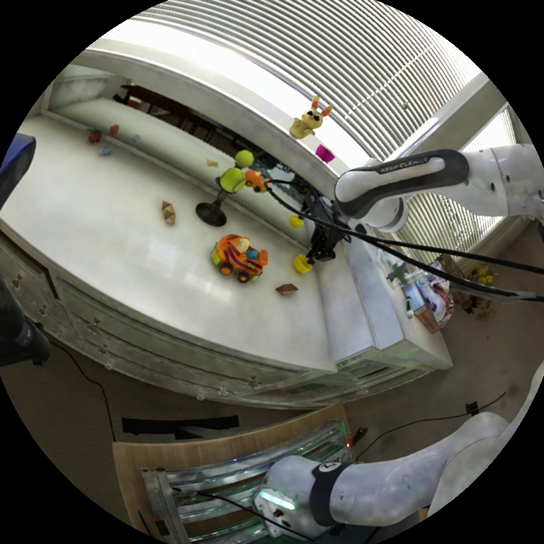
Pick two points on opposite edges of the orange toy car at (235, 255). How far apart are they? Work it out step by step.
Physical span ~ 11.8 cm
Endpoints: (214, 245), (262, 269)
Apparent span = sqrt((262 - 214)**2 + (269 - 245)**2) = 54 px
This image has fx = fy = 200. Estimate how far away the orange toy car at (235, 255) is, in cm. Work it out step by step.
Distance = focal length * physical span / apparent span = 200 * 11.8 / 54 = 43.7 cm
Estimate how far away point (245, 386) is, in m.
0.602
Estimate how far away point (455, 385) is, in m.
0.722
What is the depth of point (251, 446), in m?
0.292
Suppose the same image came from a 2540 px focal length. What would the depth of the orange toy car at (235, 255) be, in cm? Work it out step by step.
Distance = focal length * physical span / apparent span = 2540 * 11.8 / 54 = 555.0 cm
